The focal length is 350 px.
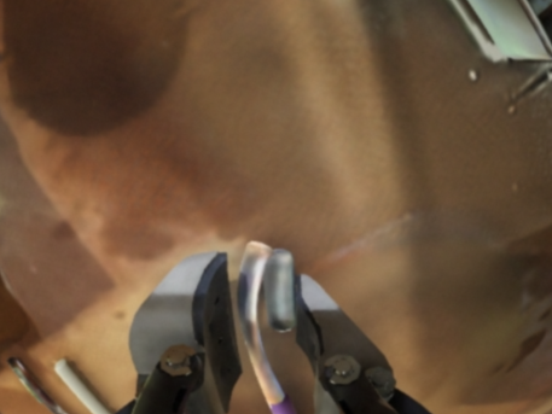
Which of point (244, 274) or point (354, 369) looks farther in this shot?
point (244, 274)

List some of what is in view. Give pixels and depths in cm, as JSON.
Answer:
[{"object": "thin bent rod", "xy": [255, 254], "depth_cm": 11.8}, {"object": "white rod", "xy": [77, 384], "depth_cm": 14.2}]

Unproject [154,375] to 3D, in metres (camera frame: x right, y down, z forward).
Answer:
(-0.026, 0.036, 0.067)

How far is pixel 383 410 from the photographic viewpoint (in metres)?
0.061

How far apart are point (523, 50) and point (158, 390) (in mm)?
141

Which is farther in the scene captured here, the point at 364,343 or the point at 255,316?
the point at 255,316

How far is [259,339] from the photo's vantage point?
0.438ft

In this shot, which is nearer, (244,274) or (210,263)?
(210,263)

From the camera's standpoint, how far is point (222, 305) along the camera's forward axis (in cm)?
10.2

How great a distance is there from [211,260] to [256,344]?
0.185ft

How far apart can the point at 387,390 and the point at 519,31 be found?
11.3 cm

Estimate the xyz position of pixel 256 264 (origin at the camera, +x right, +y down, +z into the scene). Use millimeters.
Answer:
(-7, 20, 119)

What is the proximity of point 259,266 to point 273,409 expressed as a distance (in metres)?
0.076

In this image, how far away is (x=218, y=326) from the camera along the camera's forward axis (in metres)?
0.102

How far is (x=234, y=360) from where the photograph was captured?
0.119 metres

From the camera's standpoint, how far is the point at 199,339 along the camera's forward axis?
80 mm

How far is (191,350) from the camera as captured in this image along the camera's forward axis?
0.245 ft

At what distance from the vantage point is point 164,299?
82 millimetres
